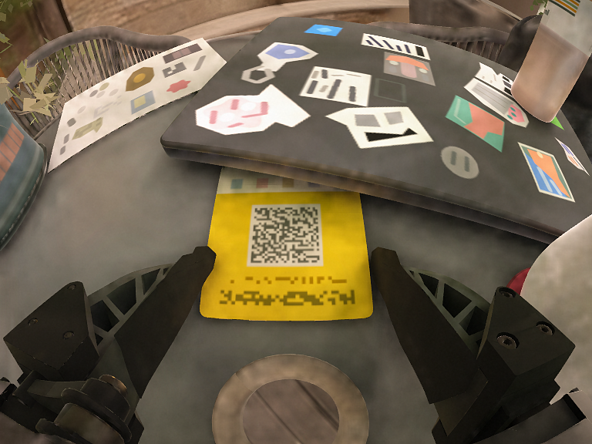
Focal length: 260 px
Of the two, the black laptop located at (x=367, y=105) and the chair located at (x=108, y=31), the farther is the chair.
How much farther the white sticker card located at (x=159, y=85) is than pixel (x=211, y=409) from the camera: 13 cm.
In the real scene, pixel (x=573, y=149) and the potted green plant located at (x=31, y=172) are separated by 49 cm, point to point.
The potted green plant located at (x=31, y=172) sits 15 cm from the camera.
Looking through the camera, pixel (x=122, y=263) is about 13 cm away.
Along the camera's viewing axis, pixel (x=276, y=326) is 11 cm out.
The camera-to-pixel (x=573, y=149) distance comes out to 14 cm.
